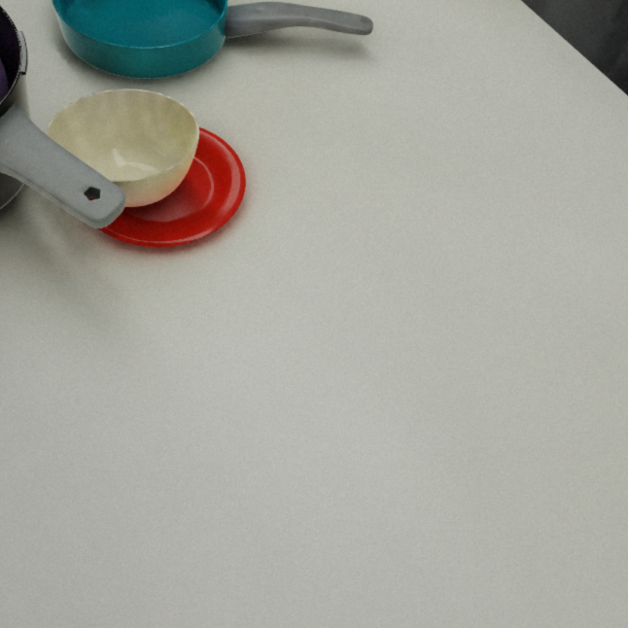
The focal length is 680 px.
- farther target (point x=528, y=560, point x=591, y=156): point x=591, y=156
- nearer the camera, point x=12, y=290 or the teal frying pan located at x=109, y=28: point x=12, y=290
- point x=166, y=232 camera range: 38.2 cm
- distance from camera to point x=493, y=527: 31.8 cm
- depth to point x=179, y=544: 30.4 cm
- point x=511, y=86 depth estimate: 48.1 cm
